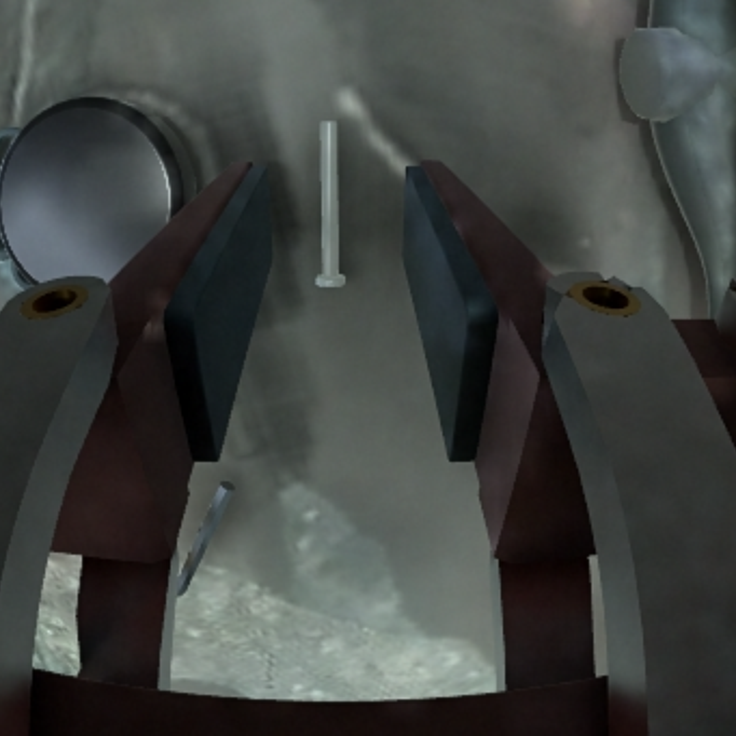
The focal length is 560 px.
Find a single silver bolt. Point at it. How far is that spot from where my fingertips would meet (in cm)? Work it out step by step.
Where the fingertips would meet: at (336, 215), depth ≈ 10.6 cm
Single silver bolt: at (331, 160), depth ≈ 12.0 cm
Forward = object depth - fingertip depth = 12.0 - 10.6 = 1.4 cm
Right of the fingertips ≈ -0.2 cm
Down from the fingertips ≈ -1.6 cm
Total distance = √(forward² + right² + down²) = √(1.4² + (-0.2)² + (-1.6)²) = 2.1 cm
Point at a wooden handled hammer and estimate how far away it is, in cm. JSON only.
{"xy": [676, 74], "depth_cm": 9.5}
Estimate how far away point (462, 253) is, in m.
0.064
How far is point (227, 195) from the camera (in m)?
0.083
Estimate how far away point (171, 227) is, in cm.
7.0
